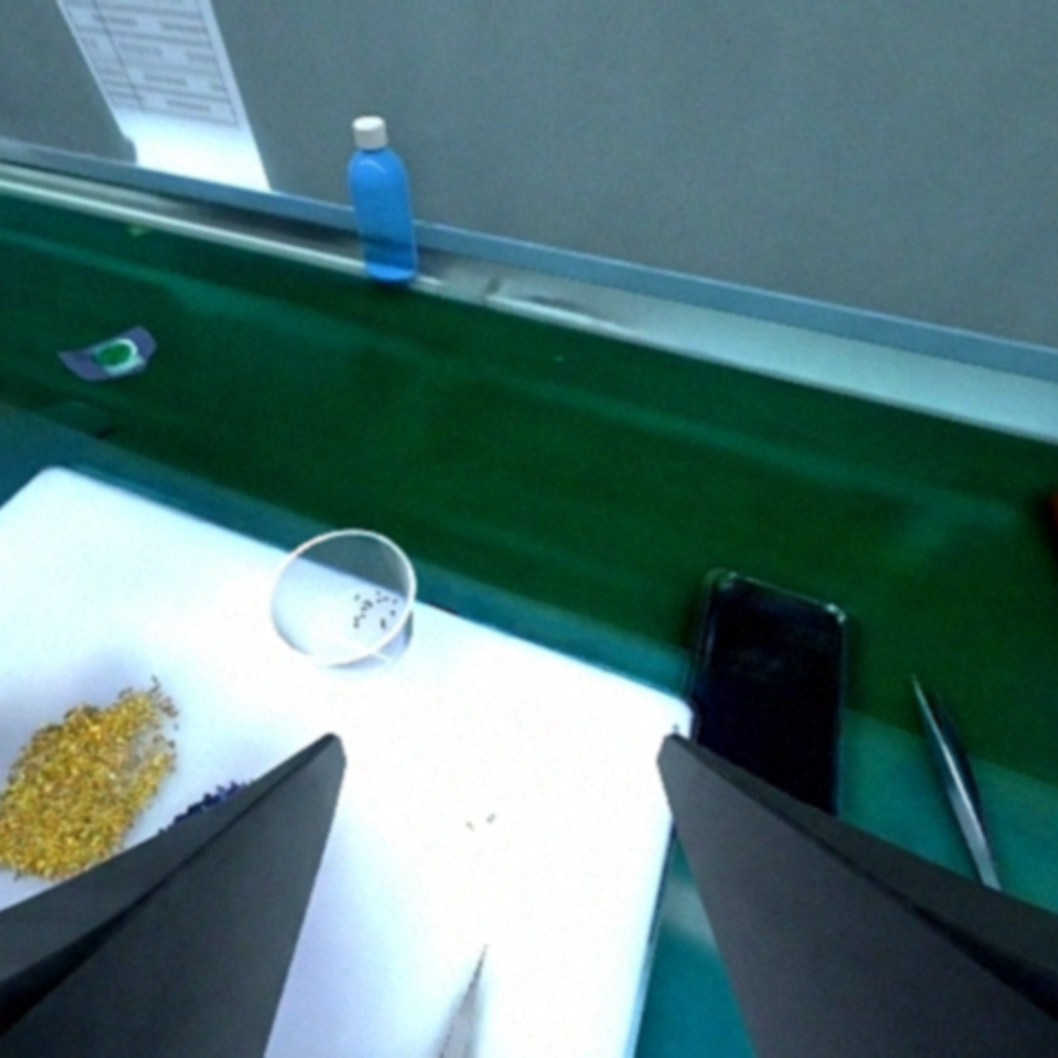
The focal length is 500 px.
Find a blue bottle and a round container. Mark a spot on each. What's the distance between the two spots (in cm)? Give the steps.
Blue bottle: at (397, 254), depth ≈ 49.2 cm
Round container: at (307, 602), depth ≈ 27.7 cm
Gap across the image ≈ 31.2 cm
Depth gap = 49.2 - 27.7 = 21.5 cm
Total distance = √(gap across the image² + depth gap²) = √(31.2² + 21.5²) = 37.9 cm
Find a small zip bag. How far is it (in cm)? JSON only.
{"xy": [93, 366], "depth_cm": 44.9}
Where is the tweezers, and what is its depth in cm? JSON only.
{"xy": [946, 752], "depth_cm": 25.6}
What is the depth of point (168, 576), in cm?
30.7
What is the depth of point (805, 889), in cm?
6.6
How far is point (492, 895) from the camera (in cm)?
21.6
